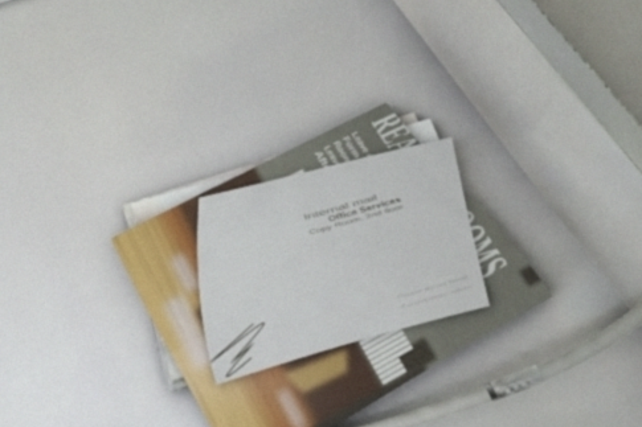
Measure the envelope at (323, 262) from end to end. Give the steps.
Real span: about 21.8 cm
Edge pixels: (200, 293), (471, 226)
Span in pixels = sqrt((471 - 200)^2 + (293 - 226)^2) = 279 px
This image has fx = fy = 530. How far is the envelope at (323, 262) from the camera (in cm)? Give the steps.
Distance = focal length * real span / span in pixels = 530 * 21.8 / 279 = 41.4 cm
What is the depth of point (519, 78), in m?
0.407
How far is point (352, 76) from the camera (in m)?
0.491
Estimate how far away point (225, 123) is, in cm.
48.2
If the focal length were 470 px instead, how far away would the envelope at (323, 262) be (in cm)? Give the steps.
Distance = focal length * real span / span in pixels = 470 * 21.8 / 279 = 36.7 cm
